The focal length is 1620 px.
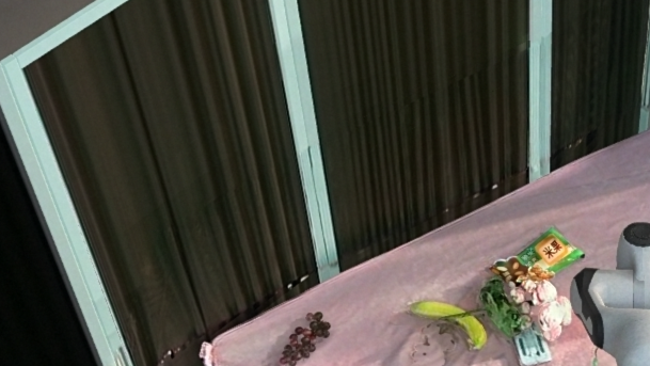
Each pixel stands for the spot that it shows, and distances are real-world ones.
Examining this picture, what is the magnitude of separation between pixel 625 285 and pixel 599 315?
6.11 inches

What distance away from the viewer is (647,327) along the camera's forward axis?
2650mm

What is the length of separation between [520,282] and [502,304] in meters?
0.094

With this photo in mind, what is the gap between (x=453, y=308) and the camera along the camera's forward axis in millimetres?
3527

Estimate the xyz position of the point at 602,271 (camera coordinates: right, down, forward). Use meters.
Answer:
(0.507, 0.162, 2.937)

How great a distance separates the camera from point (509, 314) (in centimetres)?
349.3

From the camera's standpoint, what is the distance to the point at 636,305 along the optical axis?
114.19 inches

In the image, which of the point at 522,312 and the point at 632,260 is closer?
the point at 632,260

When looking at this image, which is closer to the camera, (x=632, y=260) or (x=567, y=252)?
(x=632, y=260)

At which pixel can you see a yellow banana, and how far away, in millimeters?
(459, 321), 3513 millimeters

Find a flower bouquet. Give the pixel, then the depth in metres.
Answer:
(489,296), 3.537 metres

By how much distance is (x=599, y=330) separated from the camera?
2756 millimetres

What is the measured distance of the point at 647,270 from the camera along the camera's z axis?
9.544ft

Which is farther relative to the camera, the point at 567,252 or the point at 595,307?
the point at 567,252

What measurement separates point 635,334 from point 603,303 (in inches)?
8.27

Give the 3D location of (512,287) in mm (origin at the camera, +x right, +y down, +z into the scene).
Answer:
(412, 229, 3532)

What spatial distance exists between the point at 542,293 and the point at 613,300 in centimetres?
55.8

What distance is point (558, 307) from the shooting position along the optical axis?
3.438 metres

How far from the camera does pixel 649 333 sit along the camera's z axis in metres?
2.630
